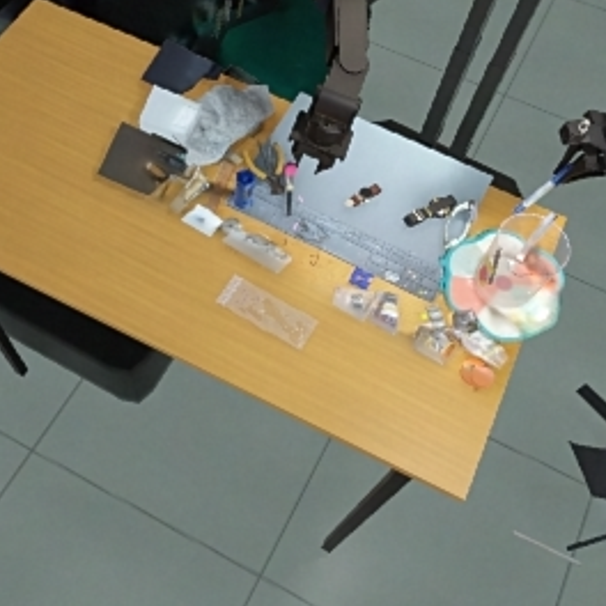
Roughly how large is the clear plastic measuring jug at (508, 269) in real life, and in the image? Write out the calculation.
Physical span ≈ 16.8 cm
Edge pixels: (482, 294), (555, 225)
Apparent span = √((555 − 482)² + (294 − 225)²) = 100 px
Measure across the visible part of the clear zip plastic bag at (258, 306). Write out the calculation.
Physical span ≈ 17.4 cm
Edge pixels: (225, 288), (309, 335)
Apparent span = √((309 − 225)² + (335 − 288)²) = 96 px
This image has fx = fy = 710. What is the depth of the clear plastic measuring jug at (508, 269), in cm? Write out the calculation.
Depth = focal length × physical span / apparent span = 710 × 16.8 / 100 = 119.3 cm
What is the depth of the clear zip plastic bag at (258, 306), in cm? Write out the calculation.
Depth = focal length × physical span / apparent span = 710 × 17.4 / 96 = 128.7 cm
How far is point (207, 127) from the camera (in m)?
1.448
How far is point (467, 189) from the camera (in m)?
1.419
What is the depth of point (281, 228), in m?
1.362
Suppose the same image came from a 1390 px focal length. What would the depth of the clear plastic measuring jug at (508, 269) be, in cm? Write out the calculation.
Depth = focal length × physical span / apparent span = 1390 × 16.8 / 100 = 233.5 cm
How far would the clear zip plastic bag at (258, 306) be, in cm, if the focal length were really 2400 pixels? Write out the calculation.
Depth = focal length × physical span / apparent span = 2400 × 17.4 / 96 = 435.0 cm
